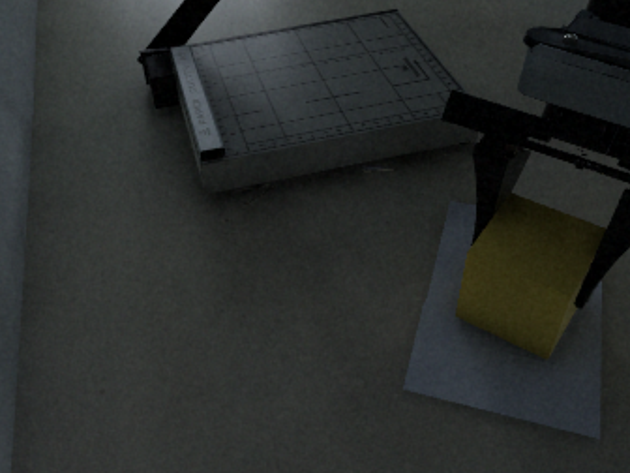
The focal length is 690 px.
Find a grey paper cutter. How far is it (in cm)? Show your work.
Location: (355, 76)
Edges: (186, 121), (455, 77)
Size in the image = sqrt((455 - 186)^2 + (121 - 77)^2) = 273 px
True size ≈ 22.2 cm
Depth = focal length * true size / size in the image = 690 * 22.2 / 273 = 56.1 cm
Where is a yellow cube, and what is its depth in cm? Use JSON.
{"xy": [527, 280], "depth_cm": 37.1}
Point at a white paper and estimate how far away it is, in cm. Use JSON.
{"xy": [488, 380], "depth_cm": 39.5}
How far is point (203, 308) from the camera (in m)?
0.45
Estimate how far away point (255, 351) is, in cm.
41.9
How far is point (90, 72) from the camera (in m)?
0.67
